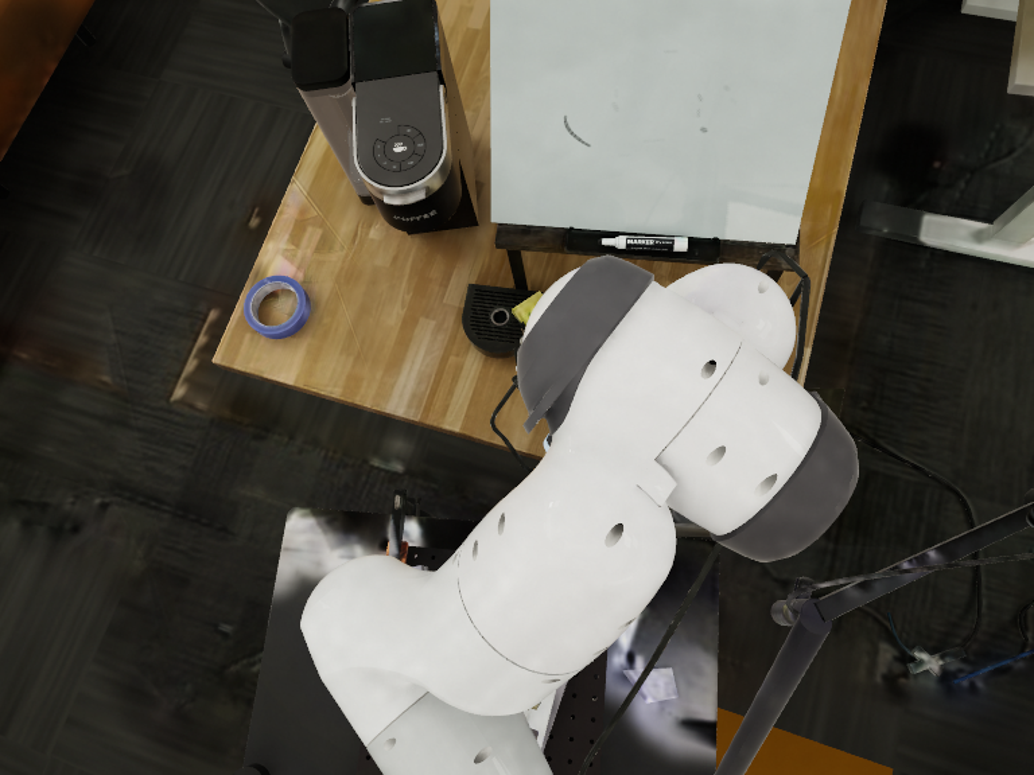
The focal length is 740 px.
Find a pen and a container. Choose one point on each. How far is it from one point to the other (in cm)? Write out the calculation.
Pen: at (667, 245), depth: about 96.2 cm
Container: at (322, 26), depth: about 100.2 cm
Difference in the image plane: about 54.7 cm
Depth difference = 100.2 - 96.2 = 4.0 cm
Total distance = sqrt(difference in the image plane^2 + depth difference^2) = sqrt(54.7^2 + 4.0^2) = 54.8 cm
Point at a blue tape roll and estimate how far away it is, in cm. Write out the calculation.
Position in the image: (255, 295)
Edges: (254, 329), (300, 283)
Apparent span = sqrt((300 - 254)^2 + (329 - 283)^2) = 65 px
Actual span: about 10.3 cm
Depth = focal length * actual span / apparent span = 740 * 10.3 / 65 = 117.3 cm
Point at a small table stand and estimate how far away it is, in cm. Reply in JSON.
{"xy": [525, 233], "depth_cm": 100.8}
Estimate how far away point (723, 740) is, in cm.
164.5
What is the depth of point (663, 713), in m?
0.94
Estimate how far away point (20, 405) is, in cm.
205.0
